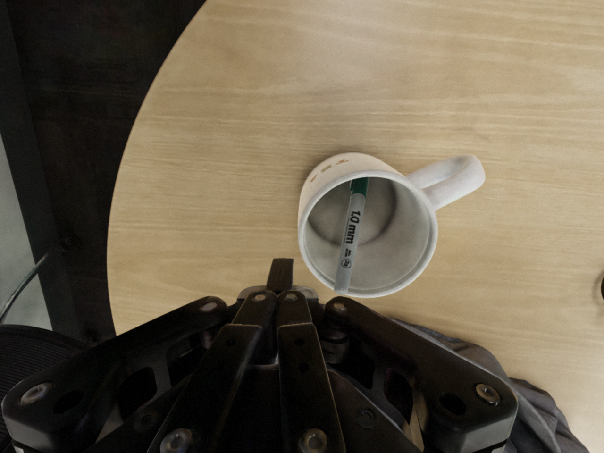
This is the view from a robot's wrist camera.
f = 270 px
### the grey pen seen at (348, 239) or point (478, 384) nearer to camera
(A) the grey pen seen at (348, 239)
(B) point (478, 384)
B

### point (579, 59) or point (552, 379) nearer to camera
(A) point (579, 59)
(B) point (552, 379)
A

### point (283, 54) or point (5, 415) nearer to camera
(A) point (5, 415)
(B) point (283, 54)
A

### point (181, 198) or point (303, 353) nearer to camera
(A) point (181, 198)
(B) point (303, 353)
B

